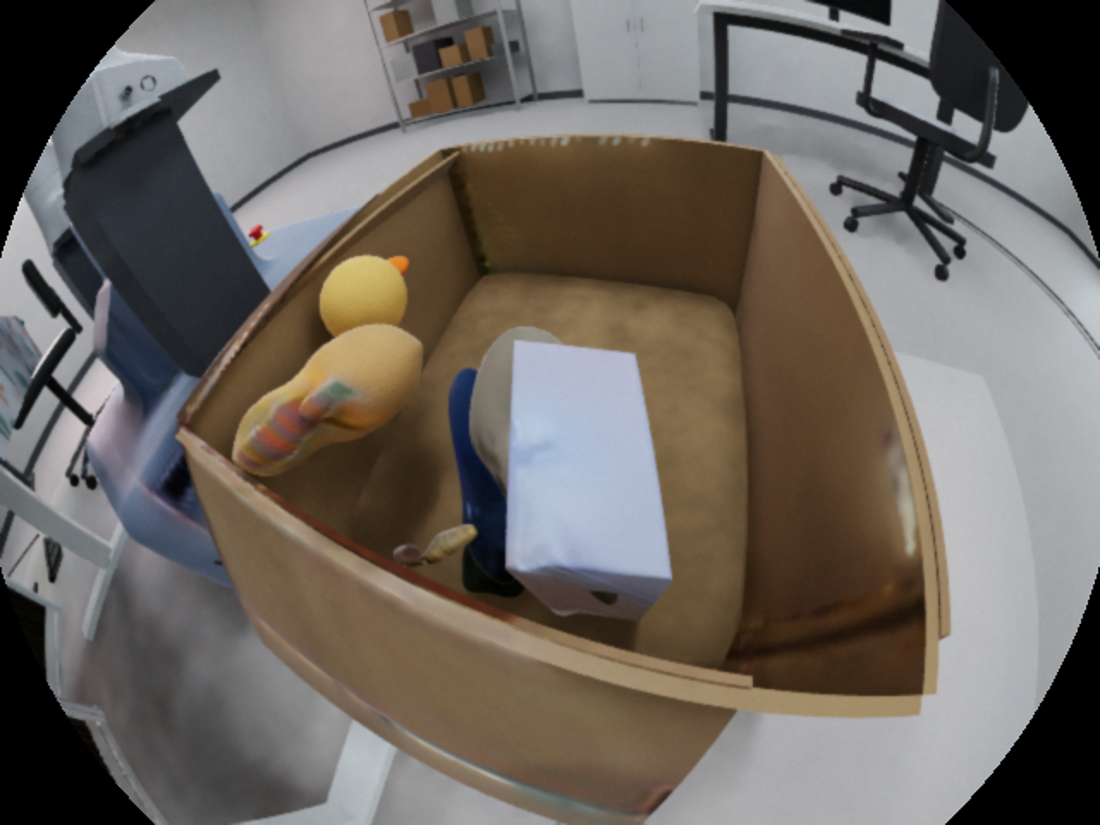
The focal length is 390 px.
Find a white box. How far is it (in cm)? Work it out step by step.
Pixel: (566, 442)
Edge pixels: (508, 478), (657, 482)
Apparent size = √((657 - 508)² + (482 - 478)²) = 149 px
Physical size ≈ 6.2 cm
Depth = focal length × physical size / apparent size = 390 × 6.2 / 149 = 16.2 cm
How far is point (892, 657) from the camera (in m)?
0.08
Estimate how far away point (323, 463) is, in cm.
33.6
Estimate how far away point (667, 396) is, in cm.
38.6
